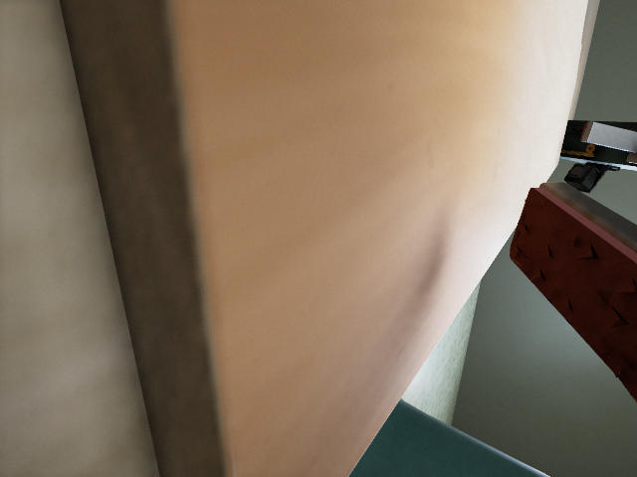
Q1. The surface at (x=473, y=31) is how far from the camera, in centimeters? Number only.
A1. 7.5

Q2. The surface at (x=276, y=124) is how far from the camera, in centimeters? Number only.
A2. 3.4

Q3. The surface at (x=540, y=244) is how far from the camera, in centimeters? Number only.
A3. 6.9

